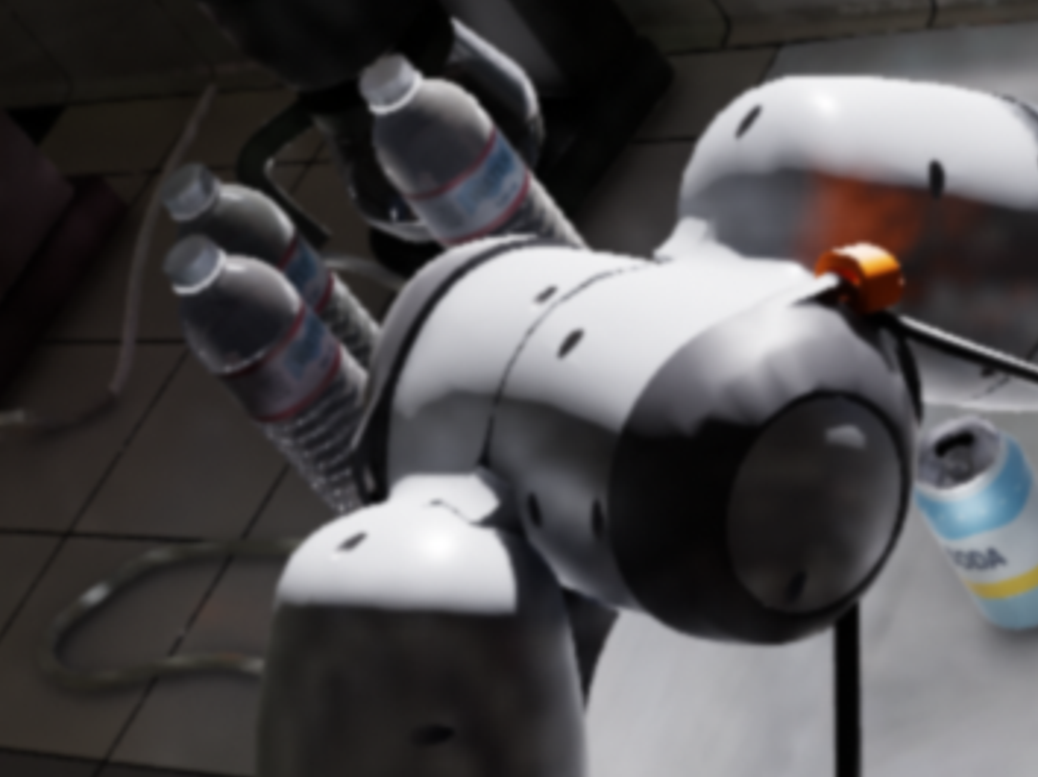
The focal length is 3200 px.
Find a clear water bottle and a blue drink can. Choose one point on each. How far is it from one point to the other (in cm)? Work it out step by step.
Clear water bottle: pixel (497, 186), depth ≈ 171.8 cm
Blue drink can: pixel (977, 464), depth ≈ 174.3 cm
Offset across the image ≈ 30.1 cm
Depth offset = 174.3 − 171.8 = 2.5 cm
Distance = √(offset across the image² + depth offset²) = √(30.1² + 2.5²) = 30.2 cm
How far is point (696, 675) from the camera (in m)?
1.758
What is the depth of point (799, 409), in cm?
96.7
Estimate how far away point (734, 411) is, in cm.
96.0
